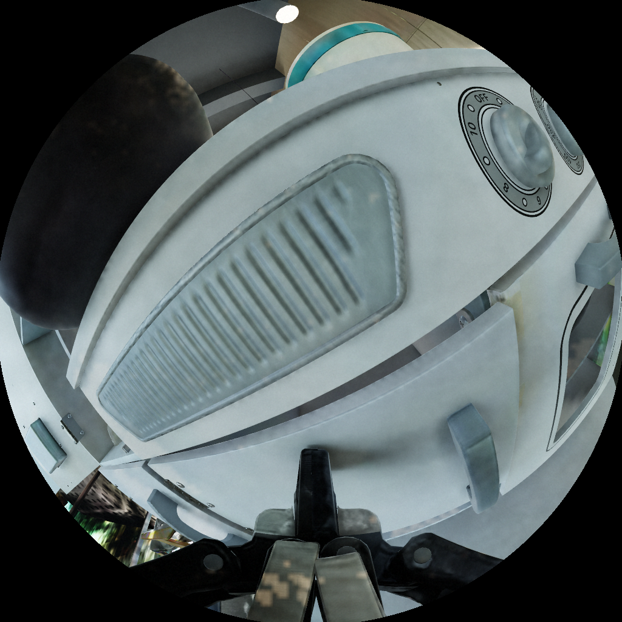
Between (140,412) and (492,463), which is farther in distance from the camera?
(140,412)

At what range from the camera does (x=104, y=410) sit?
91 mm

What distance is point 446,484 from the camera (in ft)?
0.270

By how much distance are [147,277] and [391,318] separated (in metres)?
0.084

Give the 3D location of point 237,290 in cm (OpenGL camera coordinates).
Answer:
(-2.2, 0.6, -6.1)

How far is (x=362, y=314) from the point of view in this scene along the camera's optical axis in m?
0.061

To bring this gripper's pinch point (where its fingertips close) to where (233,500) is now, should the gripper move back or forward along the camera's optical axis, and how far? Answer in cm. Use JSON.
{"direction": "forward", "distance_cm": 2.9}

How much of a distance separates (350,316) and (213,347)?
4.6 centimetres

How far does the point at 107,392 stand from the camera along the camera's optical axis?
0.082 m

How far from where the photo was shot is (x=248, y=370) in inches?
2.70

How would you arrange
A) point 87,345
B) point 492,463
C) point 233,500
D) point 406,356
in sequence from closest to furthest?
1. point 492,463
2. point 87,345
3. point 233,500
4. point 406,356

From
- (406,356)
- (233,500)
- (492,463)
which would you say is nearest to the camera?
(492,463)

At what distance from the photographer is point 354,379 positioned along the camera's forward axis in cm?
36.1

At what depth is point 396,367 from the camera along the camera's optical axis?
0.318 meters

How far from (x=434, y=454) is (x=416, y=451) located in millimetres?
11

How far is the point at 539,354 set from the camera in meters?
0.062

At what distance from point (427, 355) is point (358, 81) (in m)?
0.090

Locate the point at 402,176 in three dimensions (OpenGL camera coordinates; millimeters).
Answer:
(26, 39, -50)

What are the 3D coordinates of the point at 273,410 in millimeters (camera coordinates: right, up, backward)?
(-14, -37, -75)

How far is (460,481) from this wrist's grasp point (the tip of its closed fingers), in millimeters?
103

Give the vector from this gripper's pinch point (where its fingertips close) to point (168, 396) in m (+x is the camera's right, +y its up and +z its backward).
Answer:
(-0.065, 0.024, -0.003)

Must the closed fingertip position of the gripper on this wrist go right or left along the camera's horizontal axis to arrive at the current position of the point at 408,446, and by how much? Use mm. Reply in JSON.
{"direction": "right", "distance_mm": 38}

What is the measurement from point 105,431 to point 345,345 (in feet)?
1.422

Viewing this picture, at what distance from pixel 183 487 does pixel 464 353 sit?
19.6 centimetres

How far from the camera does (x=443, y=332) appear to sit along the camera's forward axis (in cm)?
14.1
